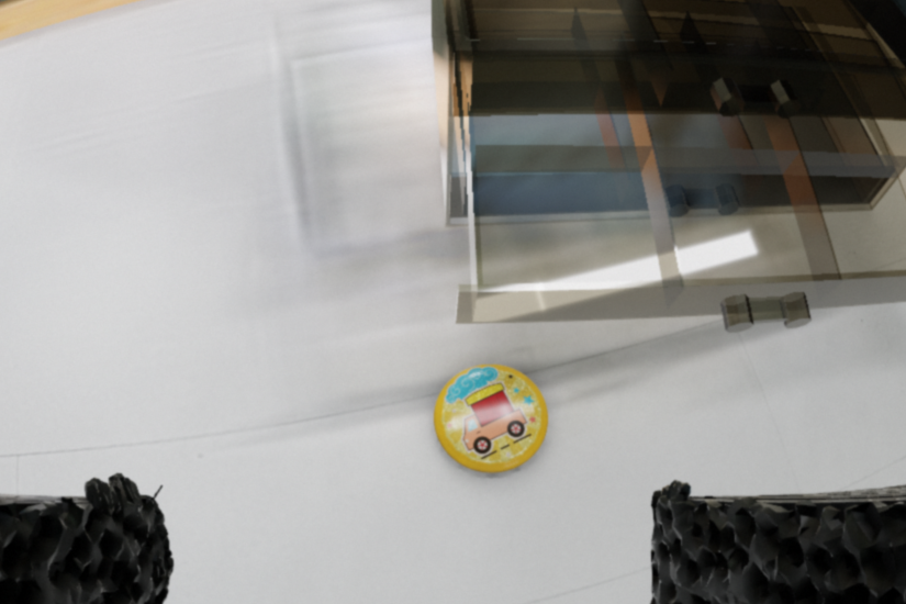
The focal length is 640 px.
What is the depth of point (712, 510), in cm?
6.5
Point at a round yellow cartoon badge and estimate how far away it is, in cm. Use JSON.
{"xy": [485, 435], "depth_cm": 22.3}
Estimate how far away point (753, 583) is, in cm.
5.3
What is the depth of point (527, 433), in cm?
22.3
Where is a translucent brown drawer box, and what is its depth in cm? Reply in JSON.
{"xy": [625, 77], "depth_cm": 21.1}
